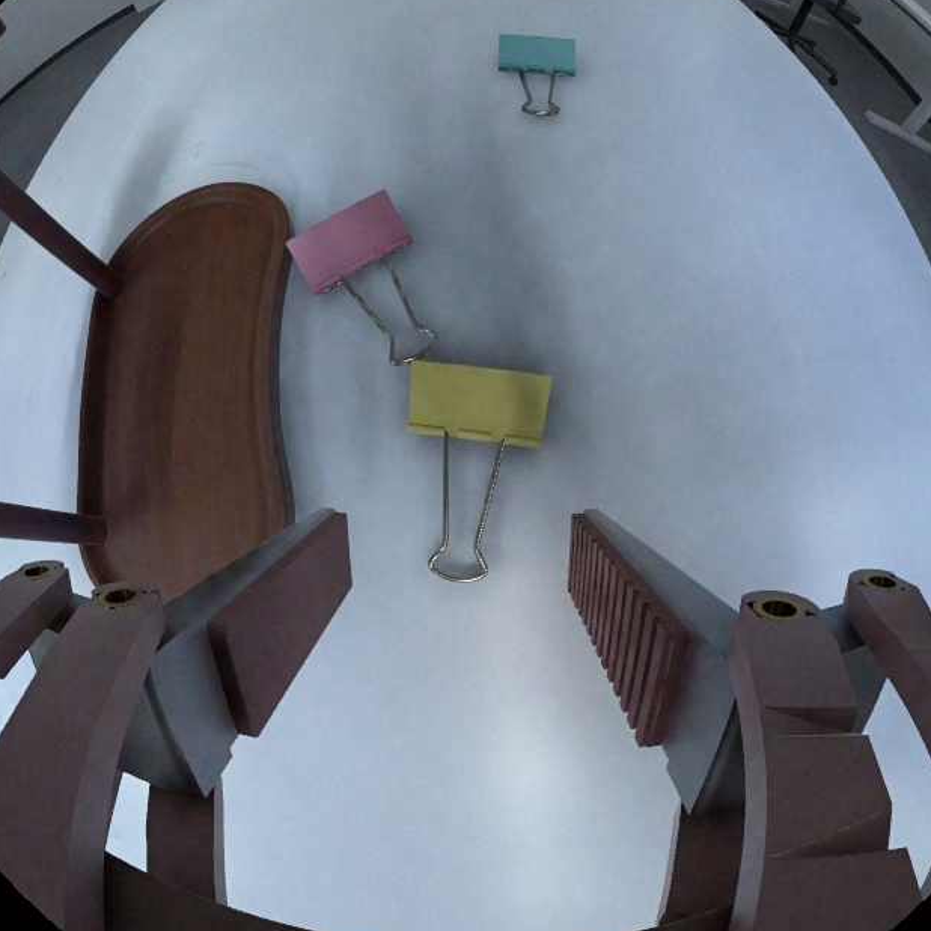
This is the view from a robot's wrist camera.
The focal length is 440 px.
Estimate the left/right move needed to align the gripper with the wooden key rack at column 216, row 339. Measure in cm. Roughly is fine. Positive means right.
-12

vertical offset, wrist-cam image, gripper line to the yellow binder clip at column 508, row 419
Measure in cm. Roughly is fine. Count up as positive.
3

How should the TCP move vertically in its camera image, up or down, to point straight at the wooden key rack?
up

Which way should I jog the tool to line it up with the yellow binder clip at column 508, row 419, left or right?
right

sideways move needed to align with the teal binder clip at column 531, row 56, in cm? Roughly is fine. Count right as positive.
4

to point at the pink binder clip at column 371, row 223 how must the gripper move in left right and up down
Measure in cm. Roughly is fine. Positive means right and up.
-4, 11

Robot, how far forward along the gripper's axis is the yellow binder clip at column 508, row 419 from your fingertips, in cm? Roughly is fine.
6

